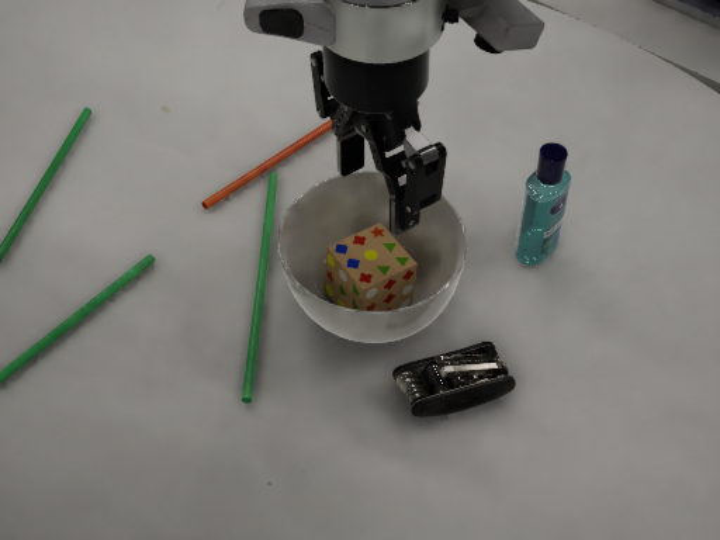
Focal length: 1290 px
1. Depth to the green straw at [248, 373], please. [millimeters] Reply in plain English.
The camera's distance to the green straw at [248, 373] comes out to 1024 millimetres.
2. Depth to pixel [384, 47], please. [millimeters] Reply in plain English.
The camera's distance to pixel [384, 47] comes out to 827 millimetres.
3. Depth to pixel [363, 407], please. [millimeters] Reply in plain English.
The camera's distance to pixel [363, 407] comes out to 1015 millimetres.
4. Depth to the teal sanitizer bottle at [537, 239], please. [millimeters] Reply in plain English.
The camera's distance to the teal sanitizer bottle at [537, 239] comes out to 1089 millimetres.
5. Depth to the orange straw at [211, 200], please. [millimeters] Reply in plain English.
The camera's distance to the orange straw at [211, 200] comes out to 1150 millimetres.
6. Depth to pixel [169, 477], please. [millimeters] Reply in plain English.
The camera's distance to pixel [169, 477] comes out to 969 millimetres.
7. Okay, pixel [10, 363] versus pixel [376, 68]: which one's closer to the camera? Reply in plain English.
Comparing pixel [10, 363] and pixel [376, 68], the smaller distance from the camera belongs to pixel [376, 68].
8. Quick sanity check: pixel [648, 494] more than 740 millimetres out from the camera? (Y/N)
Y.
